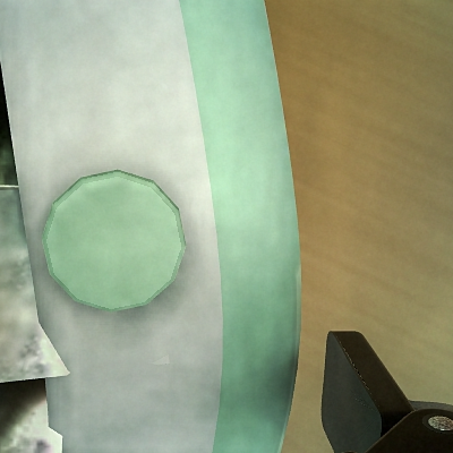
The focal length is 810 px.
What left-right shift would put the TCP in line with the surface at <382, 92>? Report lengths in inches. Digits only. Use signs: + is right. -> +2.9
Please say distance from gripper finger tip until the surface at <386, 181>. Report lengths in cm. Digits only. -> 10.2
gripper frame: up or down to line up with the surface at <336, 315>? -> down
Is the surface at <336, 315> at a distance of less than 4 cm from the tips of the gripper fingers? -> No.
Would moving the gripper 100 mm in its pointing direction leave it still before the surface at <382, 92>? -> No.
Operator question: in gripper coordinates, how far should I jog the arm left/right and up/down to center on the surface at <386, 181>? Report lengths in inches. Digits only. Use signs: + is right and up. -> (+3.0, +1.0)
